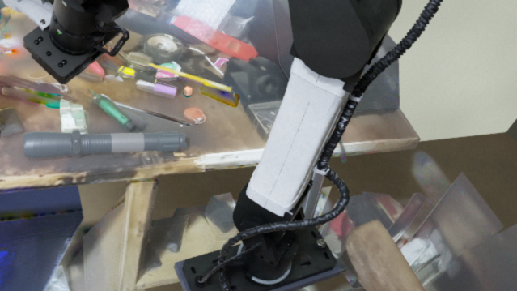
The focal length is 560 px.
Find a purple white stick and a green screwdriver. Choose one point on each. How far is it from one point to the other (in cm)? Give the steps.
Purple white stick: at (147, 87), depth: about 92.8 cm
Green screwdriver: at (116, 110), depth: about 86.8 cm
Offset across the image: about 5.7 cm
Depth offset = 92.8 - 86.8 = 6.0 cm
Total distance = sqrt(offset across the image^2 + depth offset^2) = sqrt(5.7^2 + 6.0^2) = 8.3 cm
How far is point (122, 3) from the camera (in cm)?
59.2
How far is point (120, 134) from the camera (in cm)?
81.7
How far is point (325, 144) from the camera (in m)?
0.562
